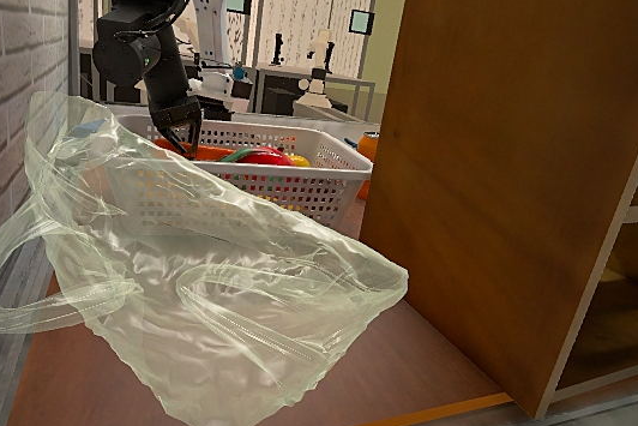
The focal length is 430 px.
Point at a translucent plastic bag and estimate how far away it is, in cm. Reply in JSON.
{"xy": [148, 270], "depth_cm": 43.2}
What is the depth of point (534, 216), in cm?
31.9
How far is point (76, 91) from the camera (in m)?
1.058
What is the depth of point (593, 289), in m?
0.290
